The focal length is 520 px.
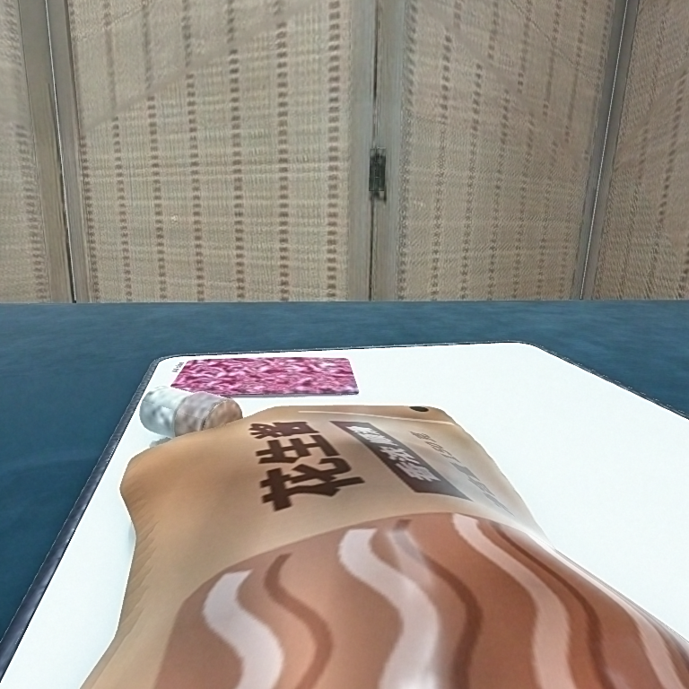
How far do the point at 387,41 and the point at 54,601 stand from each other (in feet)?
1.89

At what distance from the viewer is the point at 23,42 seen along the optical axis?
2.259 ft

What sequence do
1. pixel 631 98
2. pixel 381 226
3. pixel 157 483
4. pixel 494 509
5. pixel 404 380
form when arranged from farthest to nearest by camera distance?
pixel 631 98
pixel 381 226
pixel 404 380
pixel 157 483
pixel 494 509

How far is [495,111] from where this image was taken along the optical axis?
673 mm

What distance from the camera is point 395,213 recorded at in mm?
591

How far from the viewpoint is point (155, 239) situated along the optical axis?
0.71 metres

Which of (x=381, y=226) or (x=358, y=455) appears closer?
(x=358, y=455)

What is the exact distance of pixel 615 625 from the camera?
6.5 centimetres

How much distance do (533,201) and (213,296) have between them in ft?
1.56

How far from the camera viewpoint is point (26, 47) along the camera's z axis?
2.268ft

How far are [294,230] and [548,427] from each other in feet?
1.55

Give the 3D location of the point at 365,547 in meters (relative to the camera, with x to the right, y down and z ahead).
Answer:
(0.003, 0.031, 0.079)

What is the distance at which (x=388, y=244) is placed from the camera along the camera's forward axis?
0.59 metres

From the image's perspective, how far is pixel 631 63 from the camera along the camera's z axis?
789 millimetres

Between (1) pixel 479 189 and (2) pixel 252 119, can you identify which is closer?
(2) pixel 252 119

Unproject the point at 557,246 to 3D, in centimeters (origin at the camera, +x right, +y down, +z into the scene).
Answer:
(33.9, -15.6, 83.4)
